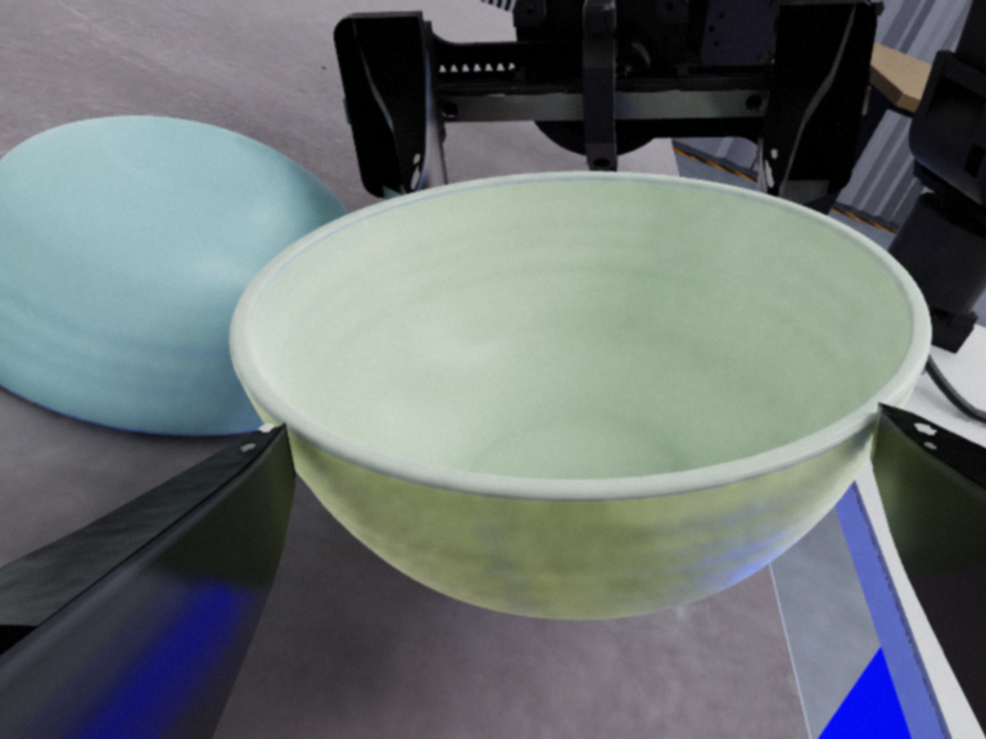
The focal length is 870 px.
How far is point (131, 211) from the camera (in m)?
0.241
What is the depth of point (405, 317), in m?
0.223
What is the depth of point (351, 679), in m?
0.207
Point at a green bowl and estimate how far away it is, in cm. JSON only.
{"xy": [425, 325], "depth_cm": 22.7}
